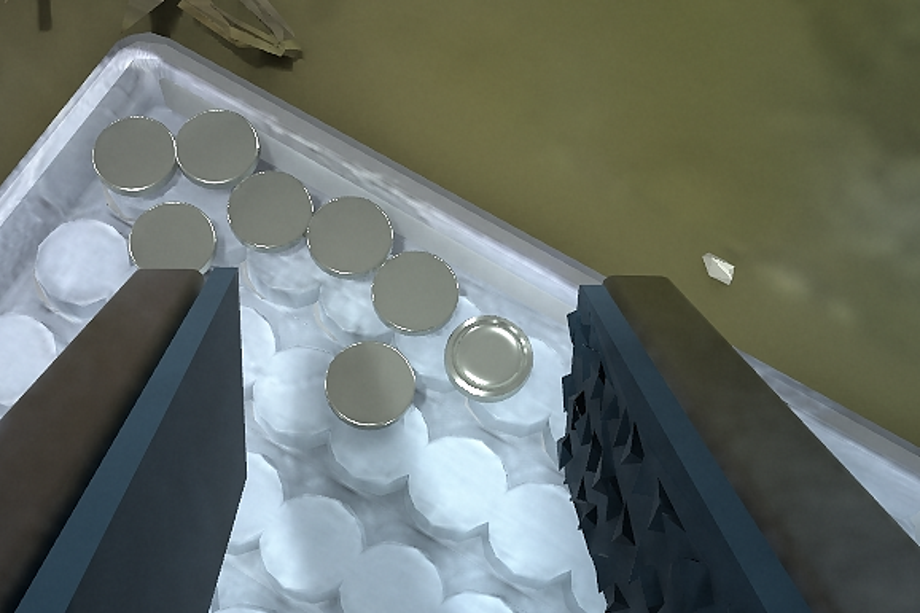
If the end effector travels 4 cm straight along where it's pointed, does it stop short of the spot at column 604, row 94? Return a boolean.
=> true
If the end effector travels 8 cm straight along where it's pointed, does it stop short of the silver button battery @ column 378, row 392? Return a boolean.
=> false
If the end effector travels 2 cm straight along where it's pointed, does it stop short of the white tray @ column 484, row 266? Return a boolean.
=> true
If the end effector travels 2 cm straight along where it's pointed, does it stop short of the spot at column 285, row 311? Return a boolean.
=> true
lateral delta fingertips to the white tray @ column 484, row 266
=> right 11 mm
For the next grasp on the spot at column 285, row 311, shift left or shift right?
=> left
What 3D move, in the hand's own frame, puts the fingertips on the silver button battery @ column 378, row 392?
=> left 3 mm, down 16 mm and forward 35 mm
